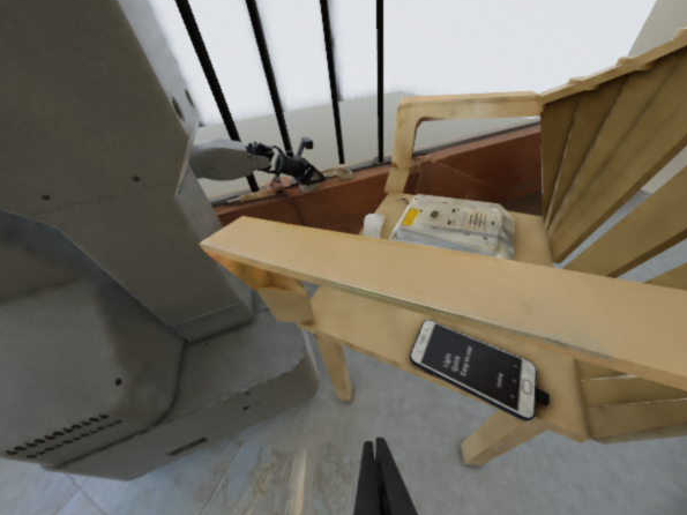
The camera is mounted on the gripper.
The white smartphone near 460,368 lies at a distance from the yellow chair near 662,352 of about 25.1 cm.
Looking through the camera, the white smartphone near 460,368 is about 30.9 cm away.
Depth-wise, of the spot at pixel 133,231 and the yellow chair near 662,352, the nearer is the yellow chair near 662,352.
The 3D distance between the spot at pixel 225,349 and the spot at pixel 394,271 comes to 56.2 cm.
Comparing the spot at pixel 125,216 with the spot at pixel 394,271, the nearer to the camera is the spot at pixel 394,271.
The spot at pixel 441,283 lies at a distance from the spot at pixel 125,216 of about 45.6 cm.
From the spot at pixel 133,231 to the spot at pixel 420,484 it is 76.6 cm.
